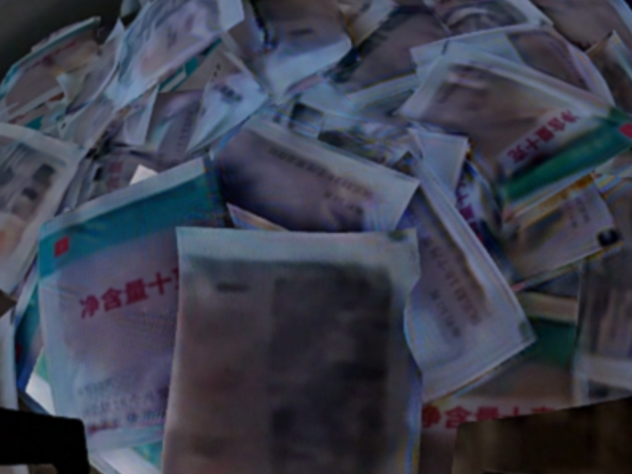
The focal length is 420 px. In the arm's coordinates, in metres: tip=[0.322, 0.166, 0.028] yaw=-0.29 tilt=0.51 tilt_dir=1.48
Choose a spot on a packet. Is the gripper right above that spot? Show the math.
Packet: pixel (37, 165)
Spot straight below the gripper: (286, 467)
Offset right in the picture ~ -0.133 m
Offset up in the picture ~ 0.139 m
Picture right, in the arm's axes = (cos(yaw), sin(yaw)) = (cos(-0.29), sin(-0.29)) = (0.958, -0.286)
Picture up, in the arm's axes = (-sin(yaw), cos(yaw)) = (0.286, 0.958)
Move = offset right * picture right + offset up * picture up = -0.133 * (0.958, -0.286) + 0.139 * (0.286, 0.958) = (-0.088, 0.171) m
Goal = tip + move = (0.322, 0.166) + (-0.088, 0.171) = (0.234, 0.337) m
Length of the move = sqrt((-0.088)**2 + 0.171**2) = 0.192 m
Lined up (within 0.02 m)? 0.192 >= 0.02, so no
